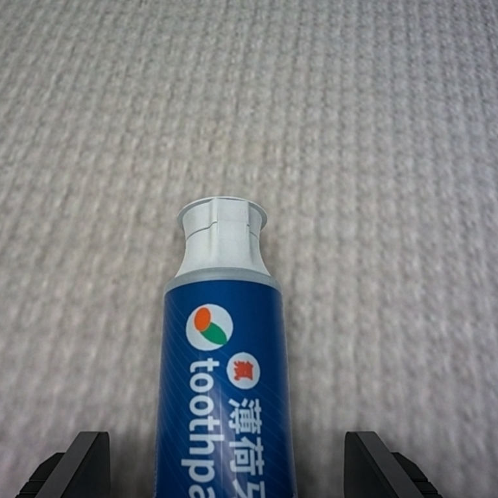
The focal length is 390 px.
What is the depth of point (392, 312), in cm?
13.7
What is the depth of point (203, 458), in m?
0.088
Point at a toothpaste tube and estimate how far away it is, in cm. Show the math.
Position in the image: (218, 343)
Edge pixels: (160, 347), (287, 347)
Span in the image = 287 - 160 = 127 px
Actual span ≈ 3.5 cm
Depth = focal length · actual span / span in the image = 390 · 3.5 / 127 = 10.7 cm
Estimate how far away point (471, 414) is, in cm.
12.3
